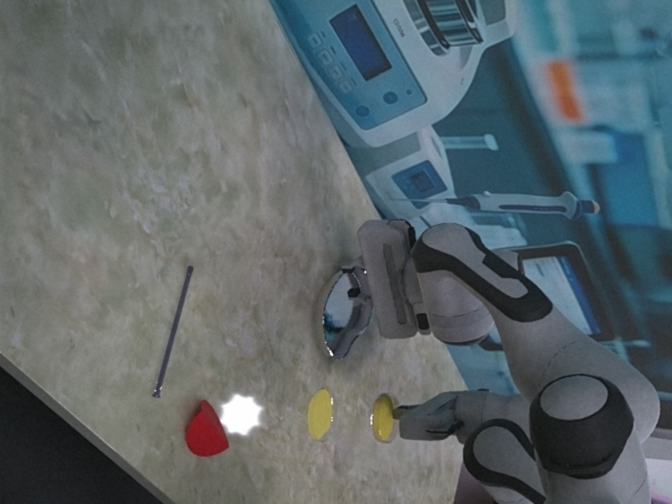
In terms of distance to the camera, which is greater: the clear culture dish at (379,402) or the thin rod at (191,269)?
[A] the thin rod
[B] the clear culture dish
B

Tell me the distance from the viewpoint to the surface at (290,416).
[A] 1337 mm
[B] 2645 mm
A

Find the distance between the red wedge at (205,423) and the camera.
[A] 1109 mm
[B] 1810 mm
A

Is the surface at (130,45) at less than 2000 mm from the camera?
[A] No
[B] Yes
B

